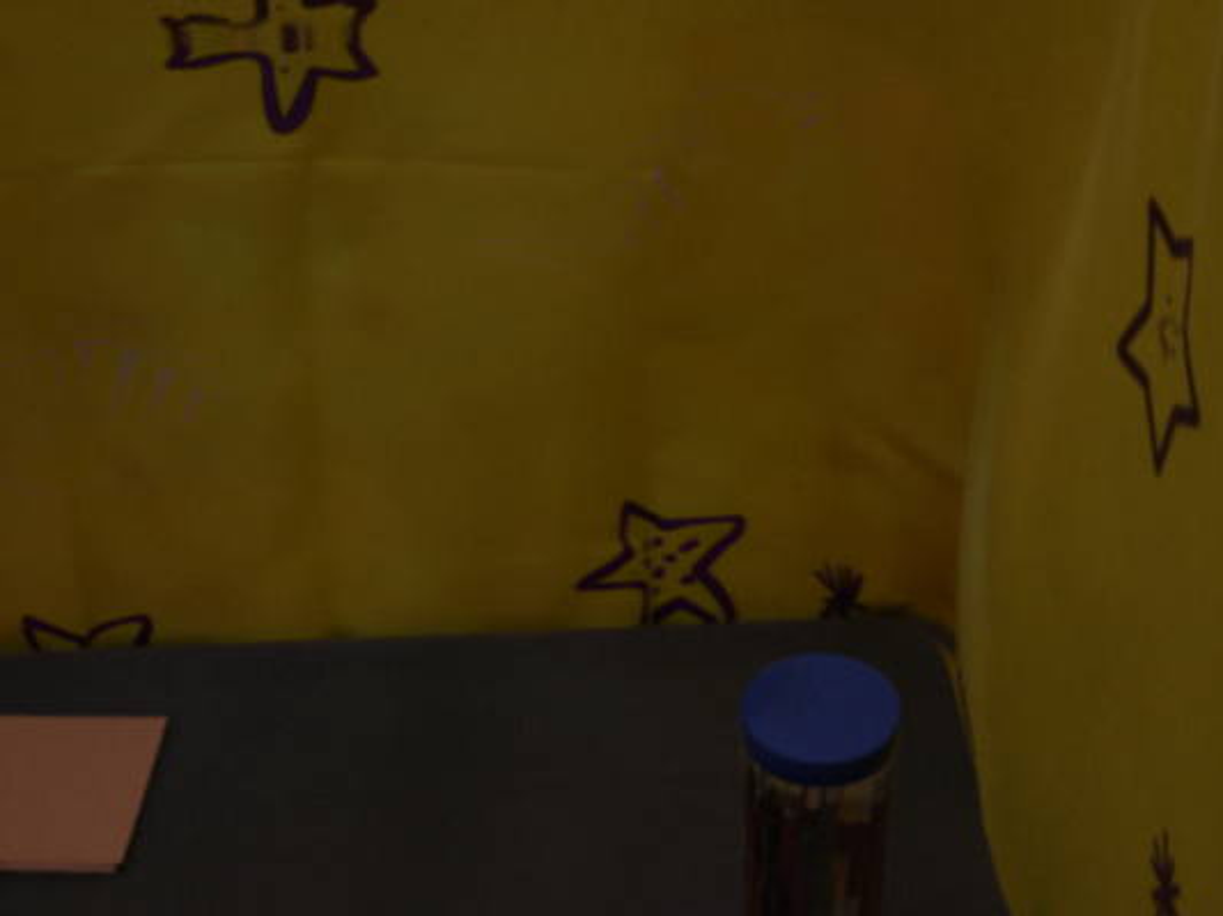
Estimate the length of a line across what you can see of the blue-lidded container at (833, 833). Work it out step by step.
True span ≈ 6.6 cm
Endpoints: (739, 831), (890, 835)
Span in pixels = √((890 - 739)² + (835 - 831)²) = 151 px
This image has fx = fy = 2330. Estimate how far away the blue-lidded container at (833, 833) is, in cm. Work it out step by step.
Distance = focal length · true span / span in pixels = 2330 · 6.6 / 151 = 101.8 cm
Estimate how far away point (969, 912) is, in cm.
117.1
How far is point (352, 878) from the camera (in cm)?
118.5
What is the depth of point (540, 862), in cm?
119.5
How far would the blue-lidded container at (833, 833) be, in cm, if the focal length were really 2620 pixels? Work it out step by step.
Distance = focal length · true span / span in pixels = 2620 · 6.6 / 151 = 114.5 cm
